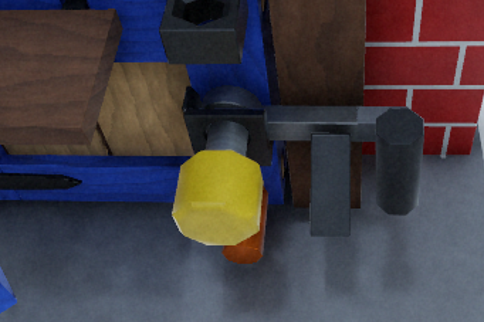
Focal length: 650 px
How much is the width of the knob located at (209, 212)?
Approximately 1.7 centimeters.
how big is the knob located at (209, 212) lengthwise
Approximately 2.7 centimeters.
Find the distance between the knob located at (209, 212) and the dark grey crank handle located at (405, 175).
Approximately 3.9 centimeters.
